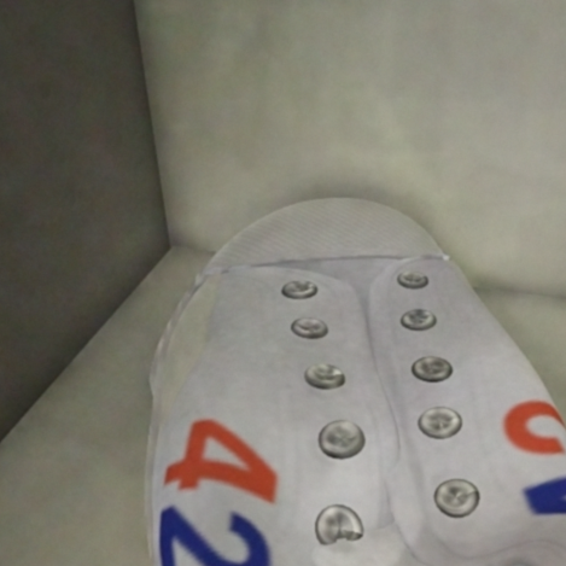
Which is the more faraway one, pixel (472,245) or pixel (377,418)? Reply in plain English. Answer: My answer is pixel (472,245).
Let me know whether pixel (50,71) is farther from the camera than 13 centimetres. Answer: yep
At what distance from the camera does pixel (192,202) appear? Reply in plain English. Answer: 29.0 centimetres.
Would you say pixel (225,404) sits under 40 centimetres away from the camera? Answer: yep
